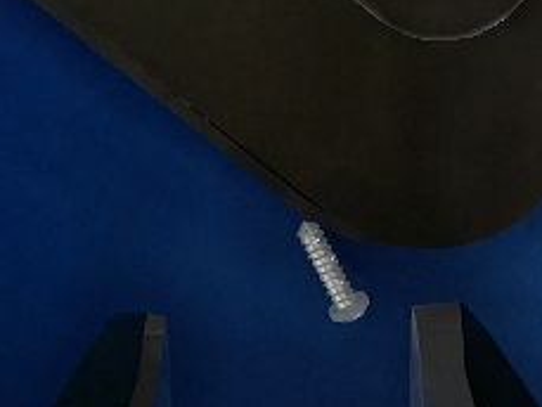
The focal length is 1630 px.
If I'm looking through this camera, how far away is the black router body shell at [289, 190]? 0.135 meters
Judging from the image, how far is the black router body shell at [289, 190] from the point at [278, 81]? 0.011 meters
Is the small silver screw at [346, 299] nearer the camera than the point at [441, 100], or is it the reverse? The point at [441, 100]
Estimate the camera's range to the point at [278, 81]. 0.129 meters
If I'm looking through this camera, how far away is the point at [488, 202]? 0.133 meters
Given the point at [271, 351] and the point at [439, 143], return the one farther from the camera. The point at [271, 351]
